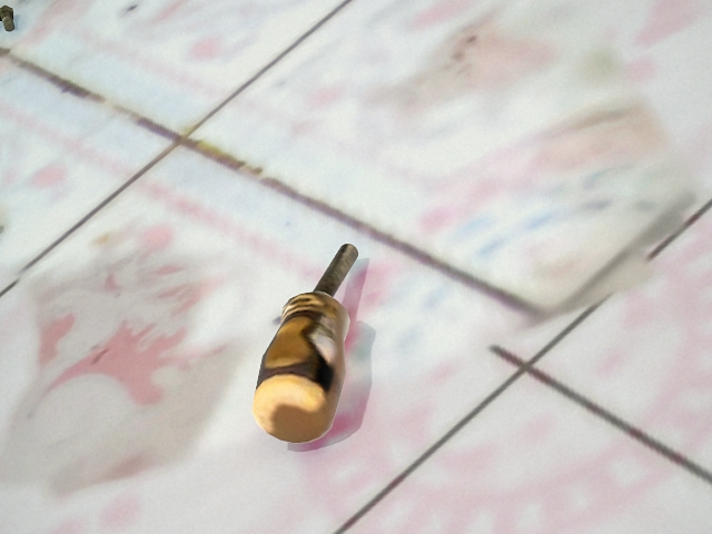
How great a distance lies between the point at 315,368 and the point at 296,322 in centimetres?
2.9

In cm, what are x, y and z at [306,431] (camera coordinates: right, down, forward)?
(-1.9, 6.3, 92.5)

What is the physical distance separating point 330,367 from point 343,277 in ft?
0.237

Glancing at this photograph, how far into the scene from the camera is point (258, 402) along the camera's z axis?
921 millimetres

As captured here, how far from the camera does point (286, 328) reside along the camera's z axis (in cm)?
94.3

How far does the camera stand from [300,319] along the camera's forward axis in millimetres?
945

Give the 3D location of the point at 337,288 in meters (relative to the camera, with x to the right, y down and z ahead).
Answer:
(-0.007, 0.009, 0.986)

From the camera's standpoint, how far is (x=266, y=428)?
927mm

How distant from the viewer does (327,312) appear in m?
0.952

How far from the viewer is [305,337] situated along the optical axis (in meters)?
0.933

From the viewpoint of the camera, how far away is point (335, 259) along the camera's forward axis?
0.998 metres

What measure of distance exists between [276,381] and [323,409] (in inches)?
0.82

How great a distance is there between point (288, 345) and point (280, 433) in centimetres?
3.4

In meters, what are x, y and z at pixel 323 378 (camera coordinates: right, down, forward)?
(-0.013, 0.043, 0.921)

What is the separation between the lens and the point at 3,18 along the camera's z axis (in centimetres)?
134.5

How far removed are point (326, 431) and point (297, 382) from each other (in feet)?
0.081

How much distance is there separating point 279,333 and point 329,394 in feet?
0.123

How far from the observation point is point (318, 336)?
0.936 meters
